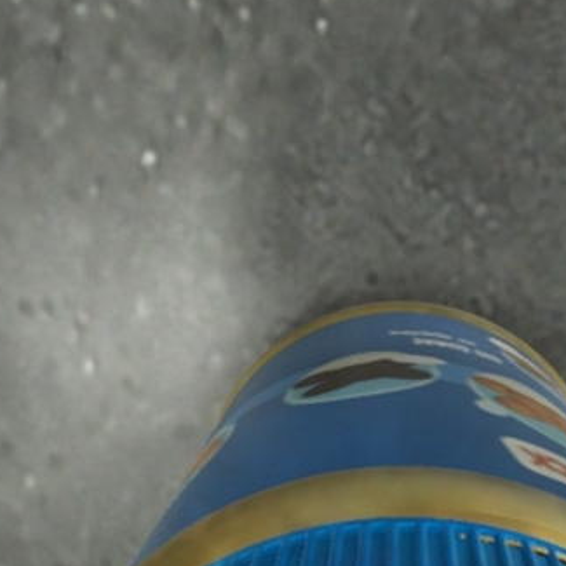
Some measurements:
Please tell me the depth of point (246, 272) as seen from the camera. 19.4 cm
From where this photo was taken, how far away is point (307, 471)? 10.1 cm
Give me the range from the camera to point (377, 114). 18.6 cm
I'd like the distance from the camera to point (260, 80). 18.8 cm
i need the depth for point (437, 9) 18.2 cm
